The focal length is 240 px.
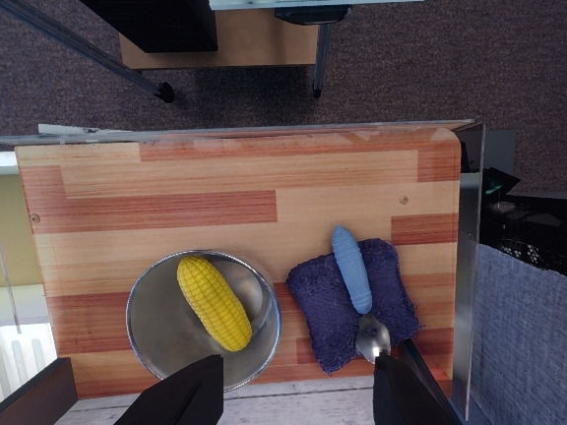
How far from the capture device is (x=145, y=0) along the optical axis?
402 mm

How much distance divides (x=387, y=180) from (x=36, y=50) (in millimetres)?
1028

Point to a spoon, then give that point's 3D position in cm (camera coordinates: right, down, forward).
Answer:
(345, 240), at (5.7, 2.4, 20.5)

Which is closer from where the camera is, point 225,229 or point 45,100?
point 225,229

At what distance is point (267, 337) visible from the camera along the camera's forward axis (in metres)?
0.21

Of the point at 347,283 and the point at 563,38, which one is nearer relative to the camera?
the point at 347,283

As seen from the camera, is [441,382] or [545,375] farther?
[441,382]

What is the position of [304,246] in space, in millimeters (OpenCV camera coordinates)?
(23, 32, 225)

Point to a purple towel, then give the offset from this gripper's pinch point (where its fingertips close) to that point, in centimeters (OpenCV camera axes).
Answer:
[326, 298], offset (3.8, 2.0, 13.3)

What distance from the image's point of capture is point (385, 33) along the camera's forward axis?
65.2cm

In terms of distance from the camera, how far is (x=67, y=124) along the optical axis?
784 millimetres

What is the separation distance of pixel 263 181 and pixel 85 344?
0.763ft

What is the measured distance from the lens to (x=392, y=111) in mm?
678

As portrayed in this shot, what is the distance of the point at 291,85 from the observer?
700mm

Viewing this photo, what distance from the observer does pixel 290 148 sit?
0.21 meters

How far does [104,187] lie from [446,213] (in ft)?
1.02

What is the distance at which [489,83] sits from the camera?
25.00 inches

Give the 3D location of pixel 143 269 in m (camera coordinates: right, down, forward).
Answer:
(-0.125, 0.052, 0.243)

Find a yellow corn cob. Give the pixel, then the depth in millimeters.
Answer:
[219,310], 200 millimeters

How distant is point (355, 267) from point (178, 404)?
164 mm
